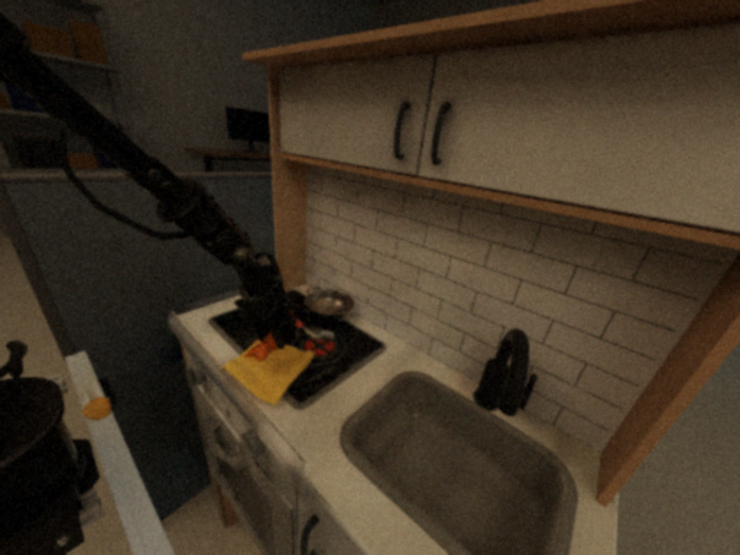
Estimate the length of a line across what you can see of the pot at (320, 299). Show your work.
True size ~ 9.8 cm
Edge pixels: (305, 302), (353, 307)
Apparent size = sqrt((353 - 305)**2 + (307 - 302)**2) = 48 px
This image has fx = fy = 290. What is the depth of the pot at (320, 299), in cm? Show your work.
Distance = focal length * true size / apparent size = 290 * 9.8 / 48 = 59.2 cm
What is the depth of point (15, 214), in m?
0.447
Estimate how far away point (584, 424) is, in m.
0.369
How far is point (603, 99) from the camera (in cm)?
23.5
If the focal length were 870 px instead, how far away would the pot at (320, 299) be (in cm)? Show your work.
Distance = focal length * true size / apparent size = 870 * 9.8 / 48 = 177.6 cm
